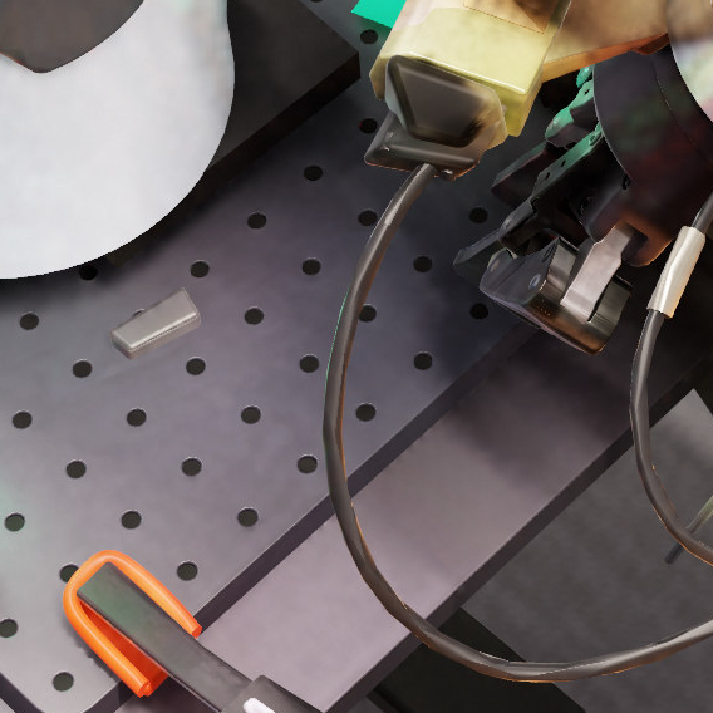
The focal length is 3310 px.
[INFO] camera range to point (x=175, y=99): 101 centimetres
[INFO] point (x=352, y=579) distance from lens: 102 centimetres
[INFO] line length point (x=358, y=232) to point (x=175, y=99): 9 centimetres
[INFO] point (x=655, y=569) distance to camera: 195 centimetres
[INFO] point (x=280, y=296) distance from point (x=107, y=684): 14 centimetres
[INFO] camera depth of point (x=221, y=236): 107 centimetres
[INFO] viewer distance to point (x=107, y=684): 99 centimetres
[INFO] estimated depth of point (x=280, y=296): 105 centimetres
